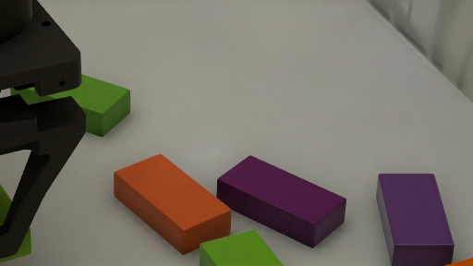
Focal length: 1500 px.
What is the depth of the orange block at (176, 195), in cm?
75.0
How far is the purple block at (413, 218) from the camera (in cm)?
69.2
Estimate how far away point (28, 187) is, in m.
0.614
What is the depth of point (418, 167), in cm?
77.2
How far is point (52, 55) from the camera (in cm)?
57.8
